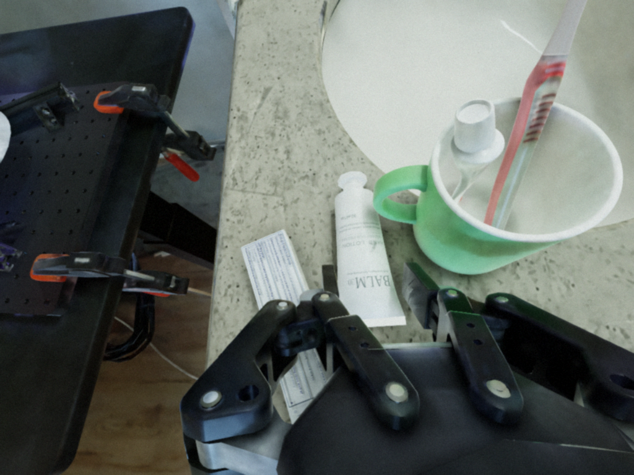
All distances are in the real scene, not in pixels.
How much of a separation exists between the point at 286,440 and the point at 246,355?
0.030 metres

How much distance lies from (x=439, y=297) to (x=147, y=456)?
1306 mm

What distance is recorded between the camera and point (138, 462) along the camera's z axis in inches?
38.53

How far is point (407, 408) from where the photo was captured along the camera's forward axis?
6.6 centimetres

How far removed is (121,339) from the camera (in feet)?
3.734

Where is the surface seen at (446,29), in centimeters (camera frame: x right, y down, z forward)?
(19.3, -31.2, 41.9)

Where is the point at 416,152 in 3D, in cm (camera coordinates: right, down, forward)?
(13.2, -11.3, 37.1)

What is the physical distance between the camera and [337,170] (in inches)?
9.50

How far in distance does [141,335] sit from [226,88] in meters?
0.950

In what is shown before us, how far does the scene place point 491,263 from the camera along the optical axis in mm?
156

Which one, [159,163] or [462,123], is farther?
[159,163]

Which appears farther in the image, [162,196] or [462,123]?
[162,196]

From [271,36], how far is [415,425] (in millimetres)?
369

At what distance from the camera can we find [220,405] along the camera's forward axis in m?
0.072

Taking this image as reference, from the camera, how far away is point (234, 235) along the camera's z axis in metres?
0.237

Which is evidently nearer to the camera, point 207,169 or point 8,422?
point 8,422

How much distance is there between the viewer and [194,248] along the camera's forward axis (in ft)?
1.849

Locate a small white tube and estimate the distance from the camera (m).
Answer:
[468,169], 0.137 m
